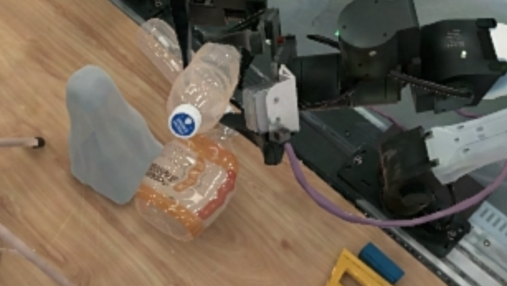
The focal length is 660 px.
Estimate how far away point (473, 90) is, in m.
0.64
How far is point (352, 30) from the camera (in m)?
0.59
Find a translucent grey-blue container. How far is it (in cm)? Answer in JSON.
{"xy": [123, 134], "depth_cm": 89.2}
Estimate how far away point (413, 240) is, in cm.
94.9
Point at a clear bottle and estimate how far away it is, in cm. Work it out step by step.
Position in the image: (195, 88)
Endpoints: (183, 70), (229, 99)
Size in pixels = √((229 - 183)² + (99 - 70)²) = 54 px
Real size ≈ 5.8 cm
Depth = focal length × real size / size in pixels = 660 × 5.8 / 54 = 70.9 cm
